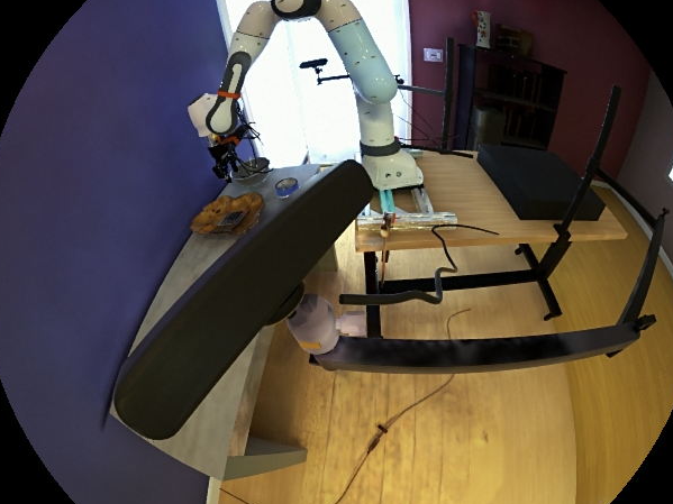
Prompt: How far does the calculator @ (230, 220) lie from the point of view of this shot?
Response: 0.84 metres.

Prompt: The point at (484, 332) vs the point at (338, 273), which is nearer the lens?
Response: The point at (484, 332).

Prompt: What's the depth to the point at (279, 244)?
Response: 0.10 metres.

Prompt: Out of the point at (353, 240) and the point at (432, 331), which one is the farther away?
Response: The point at (353, 240).

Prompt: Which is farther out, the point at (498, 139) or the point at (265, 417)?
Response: The point at (498, 139).

